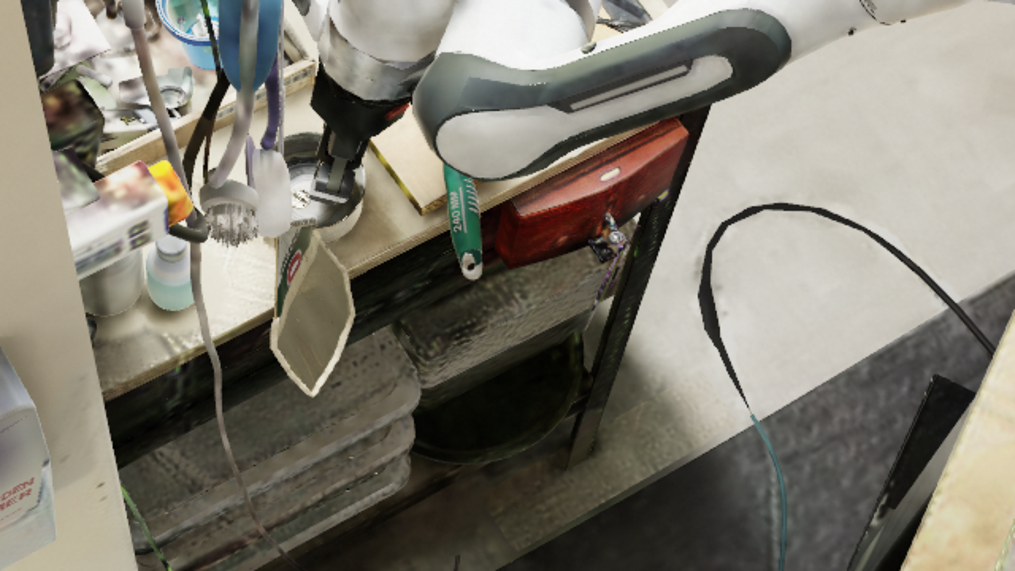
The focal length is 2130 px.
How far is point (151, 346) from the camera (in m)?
1.63
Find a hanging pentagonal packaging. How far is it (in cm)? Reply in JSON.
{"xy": [310, 297], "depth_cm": 163.5}
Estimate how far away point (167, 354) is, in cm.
162.9
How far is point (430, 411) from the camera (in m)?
2.35
